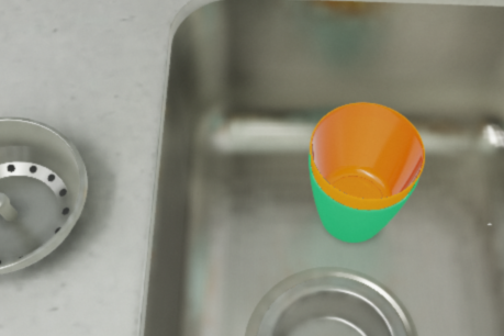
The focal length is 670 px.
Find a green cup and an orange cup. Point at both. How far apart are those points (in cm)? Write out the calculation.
Green cup: at (343, 215), depth: about 46.1 cm
Orange cup: at (371, 135), depth: about 49.4 cm
Difference across the image: about 6.1 cm
Depth difference = 49.4 - 46.1 = 3.3 cm
Straight-line distance = sqrt(difference across the image^2 + depth difference^2) = sqrt(6.1^2 + 3.3^2) = 6.9 cm
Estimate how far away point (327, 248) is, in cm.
51.7
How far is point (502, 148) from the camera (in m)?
0.570
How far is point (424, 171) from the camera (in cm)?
55.9
